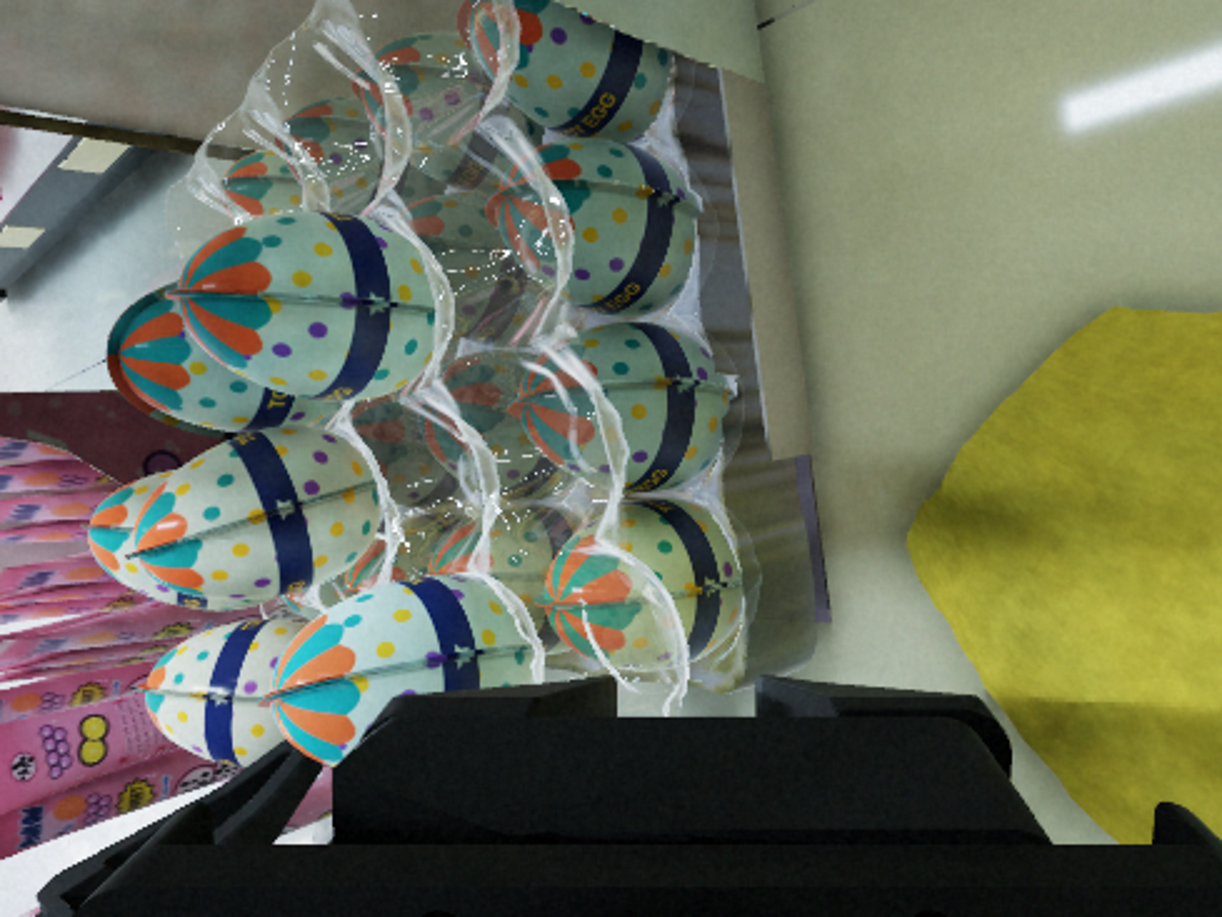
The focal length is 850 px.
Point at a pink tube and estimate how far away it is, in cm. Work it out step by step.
Pixel: (28, 765)
Opposite edges: (53, 712), (80, 781)
Span in pixels = √((80 - 53)² + (781 - 712)²) = 74 px
Real span ≈ 3.4 cm
Depth = focal length × real span / span in pixels = 850 × 3.4 / 74 = 39.1 cm
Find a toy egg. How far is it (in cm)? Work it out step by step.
Pixel: (263, 313)
Opposite edges: (299, 212), (299, 396)
Span in pixels = 396 - 212 = 184 px
Real span ≈ 4.5 cm
Depth = focal length × real span / span in pixels = 850 × 4.5 / 184 = 20.8 cm
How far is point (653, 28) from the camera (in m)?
0.22
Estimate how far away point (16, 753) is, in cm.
38.1
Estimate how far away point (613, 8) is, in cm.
21.1
